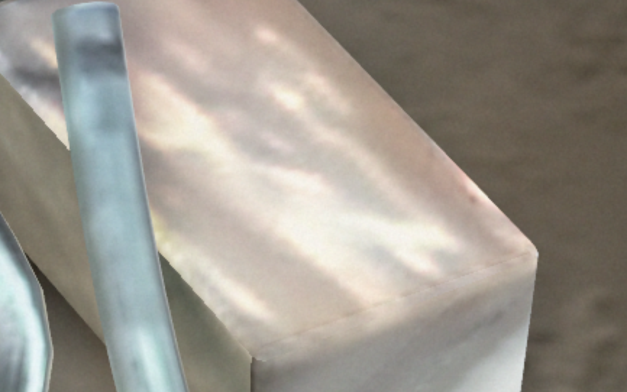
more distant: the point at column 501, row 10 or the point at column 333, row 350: point at column 501, row 10
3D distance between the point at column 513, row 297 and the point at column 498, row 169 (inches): 2
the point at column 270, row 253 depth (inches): 21
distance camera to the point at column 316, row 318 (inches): 21
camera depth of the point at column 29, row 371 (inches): 20
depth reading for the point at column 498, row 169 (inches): 23
